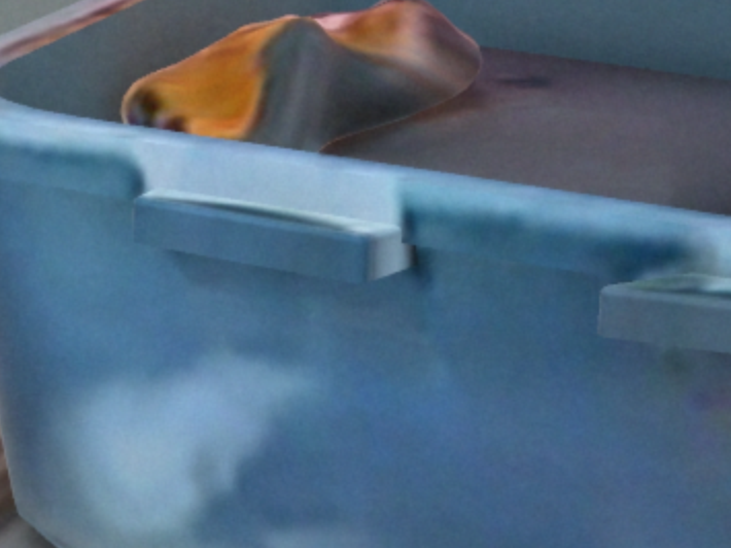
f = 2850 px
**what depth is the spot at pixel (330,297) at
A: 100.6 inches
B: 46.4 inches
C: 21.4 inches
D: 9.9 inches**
D

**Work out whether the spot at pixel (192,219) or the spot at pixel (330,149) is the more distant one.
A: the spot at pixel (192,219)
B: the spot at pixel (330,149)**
B

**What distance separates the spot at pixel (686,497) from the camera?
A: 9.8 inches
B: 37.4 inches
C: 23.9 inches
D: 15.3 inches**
A

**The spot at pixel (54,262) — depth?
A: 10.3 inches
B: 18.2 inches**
A

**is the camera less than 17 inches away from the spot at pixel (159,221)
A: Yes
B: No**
A

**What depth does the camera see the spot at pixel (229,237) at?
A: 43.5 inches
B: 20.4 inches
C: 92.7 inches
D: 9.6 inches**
D

